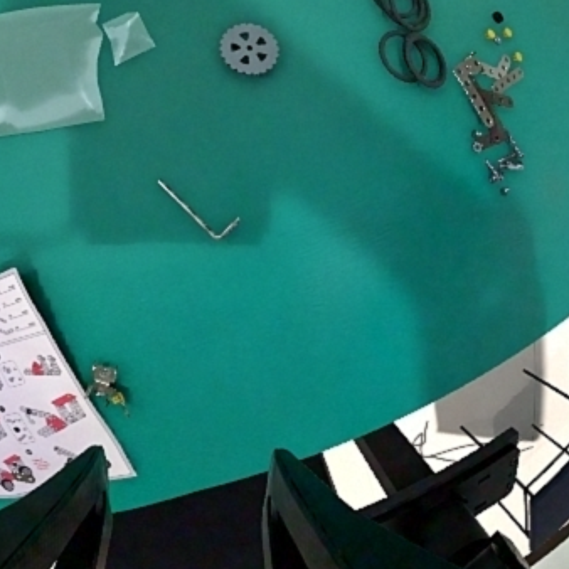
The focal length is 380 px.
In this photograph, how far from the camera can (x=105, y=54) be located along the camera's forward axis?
17.4 centimetres

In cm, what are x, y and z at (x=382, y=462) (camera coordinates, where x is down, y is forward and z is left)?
(18.1, 35.9, -11.1)

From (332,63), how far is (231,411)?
230mm

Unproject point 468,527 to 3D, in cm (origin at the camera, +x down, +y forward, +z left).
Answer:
(19.0, 24.0, -16.2)

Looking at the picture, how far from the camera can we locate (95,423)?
0.704 feet

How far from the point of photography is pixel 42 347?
0.19m

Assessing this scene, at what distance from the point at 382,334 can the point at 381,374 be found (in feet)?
0.10

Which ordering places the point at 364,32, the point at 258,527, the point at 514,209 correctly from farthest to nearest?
1. the point at 258,527
2. the point at 514,209
3. the point at 364,32

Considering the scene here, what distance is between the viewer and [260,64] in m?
0.19

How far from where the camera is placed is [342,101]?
0.21m

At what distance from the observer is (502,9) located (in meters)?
0.23

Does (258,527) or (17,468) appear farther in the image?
(258,527)

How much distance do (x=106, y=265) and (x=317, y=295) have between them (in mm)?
127

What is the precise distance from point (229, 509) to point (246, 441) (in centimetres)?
42.8

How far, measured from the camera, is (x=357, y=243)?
231 millimetres

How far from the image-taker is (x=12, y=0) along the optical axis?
0.15m

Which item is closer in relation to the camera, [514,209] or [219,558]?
[514,209]
